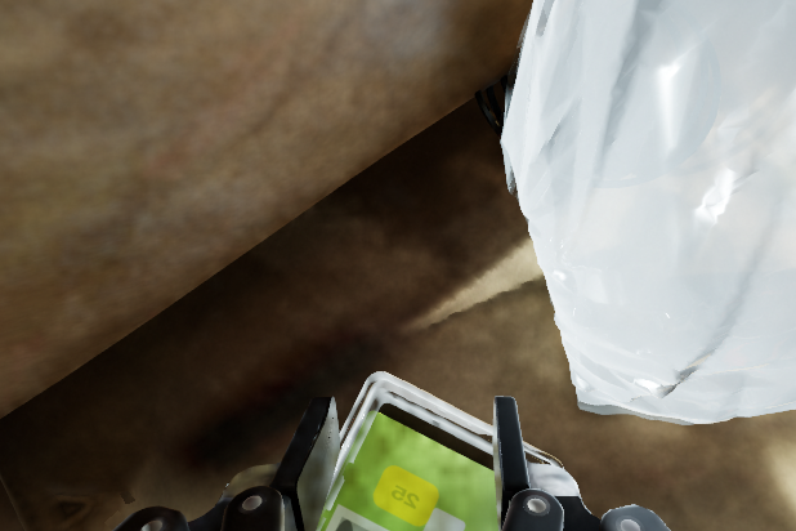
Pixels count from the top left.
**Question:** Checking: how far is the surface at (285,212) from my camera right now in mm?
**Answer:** Approx. 175 millimetres.

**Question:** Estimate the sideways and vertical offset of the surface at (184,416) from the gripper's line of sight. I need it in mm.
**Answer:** 118 millimetres to the left; 44 millimetres down.

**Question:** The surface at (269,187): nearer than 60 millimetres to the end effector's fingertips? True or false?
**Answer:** False.

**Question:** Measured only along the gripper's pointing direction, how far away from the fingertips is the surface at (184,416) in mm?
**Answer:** Approx. 56 millimetres.

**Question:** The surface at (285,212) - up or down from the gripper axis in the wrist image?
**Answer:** Up.

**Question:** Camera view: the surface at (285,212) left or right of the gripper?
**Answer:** Left.

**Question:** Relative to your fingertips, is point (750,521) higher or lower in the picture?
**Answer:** Lower.

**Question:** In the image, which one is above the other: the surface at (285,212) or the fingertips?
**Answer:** The surface at (285,212).

